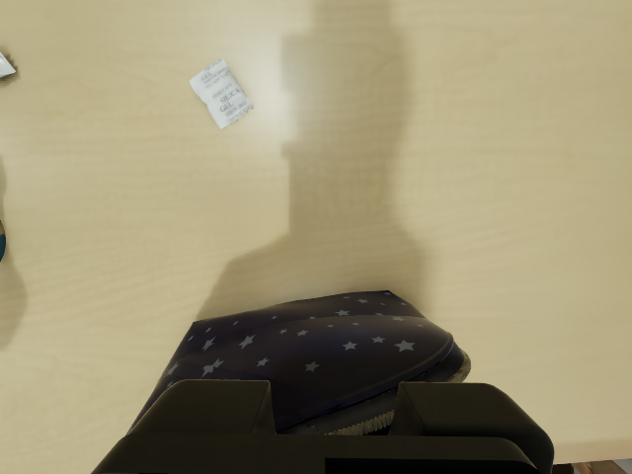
Report the point-to-point distance between the small white silica gel sachet at <222, 106> and pixel <541, 114>. A rough figure will do. Tell me briefly.
Answer: Straight line: 27 centimeters.
Tell me the distance from the camera to the small white silica gel sachet at <222, 106>. A rough figure will do. Tell me briefly.
Answer: Somewhere near 19 centimeters.
What's the depth of pixel <541, 114> in this frame? A rough figure will do. Tell me briefly.
Answer: About 19 centimeters.
For my depth test, please say which of pixel <407, 340> and pixel <205, 128> is the farther object. Answer in a sentence.
Answer: The more distant is pixel <205, 128>.
What's the depth to pixel <31, 93>? A rough figure will do. Tell me briefly.
Answer: 19 centimeters from the camera.
